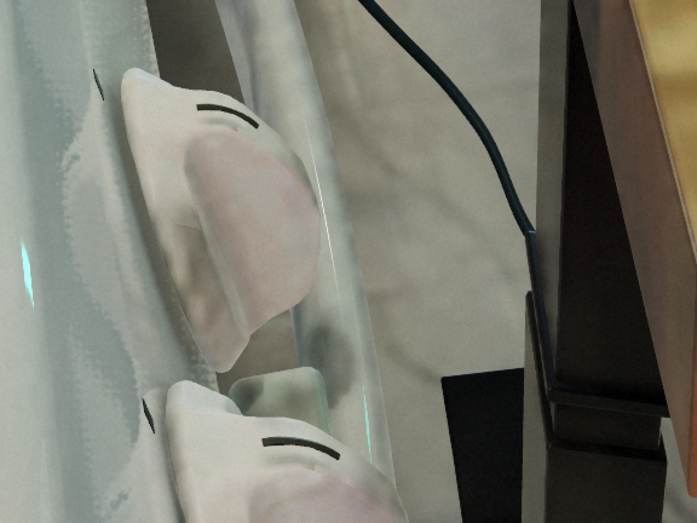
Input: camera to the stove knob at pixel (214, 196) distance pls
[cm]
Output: 34.6
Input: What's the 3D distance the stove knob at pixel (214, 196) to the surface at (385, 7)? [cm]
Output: 146.7
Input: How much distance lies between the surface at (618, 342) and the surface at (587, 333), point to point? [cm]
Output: 1.3
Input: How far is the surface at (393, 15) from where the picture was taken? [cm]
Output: 178.6
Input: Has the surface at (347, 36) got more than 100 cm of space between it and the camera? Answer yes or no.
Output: yes
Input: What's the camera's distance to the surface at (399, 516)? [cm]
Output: 29.9
